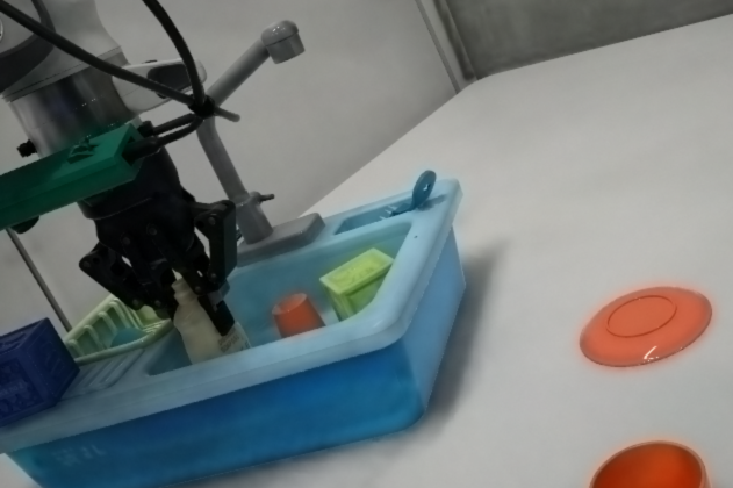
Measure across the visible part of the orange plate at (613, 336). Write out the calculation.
True span ≈ 9.8 cm
Opposite edges: (579, 348), (710, 304)
Apparent span = √((710 − 579)² + (348 − 304)²) = 138 px
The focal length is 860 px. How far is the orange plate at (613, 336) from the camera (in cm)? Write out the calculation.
Distance from the camera = focal length × true span / apparent span = 860 × 9.8 / 138 = 61.1 cm
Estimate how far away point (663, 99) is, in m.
1.086
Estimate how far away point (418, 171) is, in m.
1.223
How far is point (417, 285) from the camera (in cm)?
61.9
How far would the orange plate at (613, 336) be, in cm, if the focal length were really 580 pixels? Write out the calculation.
Distance from the camera = focal length × true span / apparent span = 580 × 9.8 / 138 = 41.2 cm
